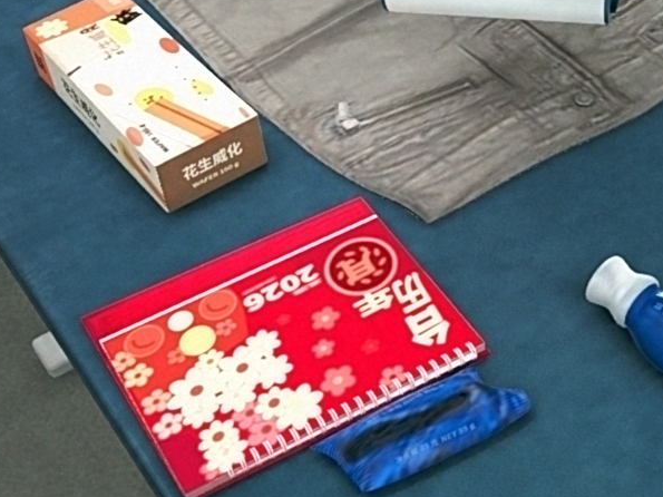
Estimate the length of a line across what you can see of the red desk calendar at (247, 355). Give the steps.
Actual size ≈ 21.1 cm
Edges: (134, 411), (422, 269)
Apparent size = √((422 - 134)² + (411 - 269)²) = 321 px
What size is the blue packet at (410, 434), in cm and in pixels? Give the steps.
Actual size ≈ 10.9 cm
Edges: (342, 469), (502, 388)
Apparent size = √((502 - 342)² + (469 - 388)²) = 179 px
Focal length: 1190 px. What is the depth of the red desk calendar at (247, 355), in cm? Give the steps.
Depth = focal length · actual size / apparent size = 1190 · 21.1 / 321 = 78.2 cm
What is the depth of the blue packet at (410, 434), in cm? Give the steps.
Depth = focal length · actual size / apparent size = 1190 · 10.9 / 179 = 72.5 cm
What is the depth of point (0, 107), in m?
0.97
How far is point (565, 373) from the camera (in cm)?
74.1
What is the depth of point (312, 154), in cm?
89.4
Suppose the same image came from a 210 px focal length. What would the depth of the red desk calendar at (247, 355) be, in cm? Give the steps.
Depth = focal length · actual size / apparent size = 210 · 21.1 / 321 = 13.8 cm
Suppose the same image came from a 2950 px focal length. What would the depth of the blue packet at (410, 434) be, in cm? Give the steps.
Depth = focal length · actual size / apparent size = 2950 · 10.9 / 179 = 179.6 cm
